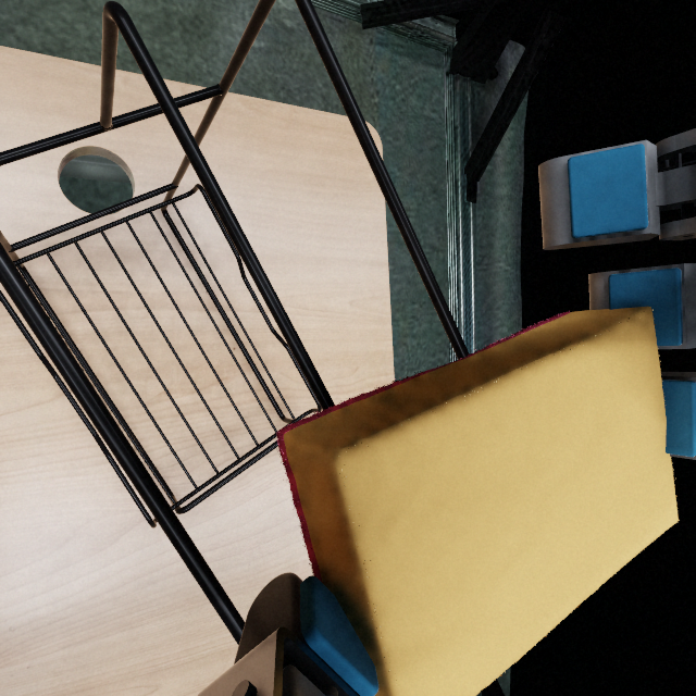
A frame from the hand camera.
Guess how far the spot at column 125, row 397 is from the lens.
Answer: ~35.8 cm
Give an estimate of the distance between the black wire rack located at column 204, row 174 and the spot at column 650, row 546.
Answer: ~140.6 cm
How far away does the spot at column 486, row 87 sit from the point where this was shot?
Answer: ~142.9 cm
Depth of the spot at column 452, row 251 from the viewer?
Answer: ~132.0 cm
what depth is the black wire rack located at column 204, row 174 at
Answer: ~12.7 cm
